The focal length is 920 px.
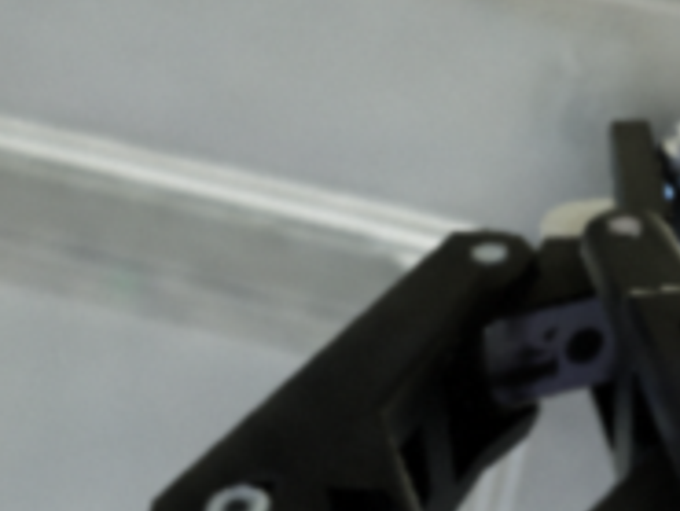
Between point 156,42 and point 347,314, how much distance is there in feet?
0.221

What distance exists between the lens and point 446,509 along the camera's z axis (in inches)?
4.51

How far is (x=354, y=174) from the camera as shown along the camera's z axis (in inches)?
7.12

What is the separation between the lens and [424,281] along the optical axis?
0.114 metres

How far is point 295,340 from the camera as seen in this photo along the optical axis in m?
0.179

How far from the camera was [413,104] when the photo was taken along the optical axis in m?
0.181

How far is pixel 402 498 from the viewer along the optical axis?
0.277 feet

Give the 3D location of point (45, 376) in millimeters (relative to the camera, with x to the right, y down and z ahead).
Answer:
(-51, 21, 186)

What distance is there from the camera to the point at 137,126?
192 millimetres

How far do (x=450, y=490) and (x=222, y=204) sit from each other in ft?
0.301

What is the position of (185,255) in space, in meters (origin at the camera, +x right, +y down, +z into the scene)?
(-0.028, -0.001, 0.190)

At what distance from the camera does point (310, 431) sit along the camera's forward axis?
0.307 ft

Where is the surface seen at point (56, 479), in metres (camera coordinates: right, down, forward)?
(-0.047, 0.039, 0.182)

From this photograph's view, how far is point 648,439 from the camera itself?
0.334 ft
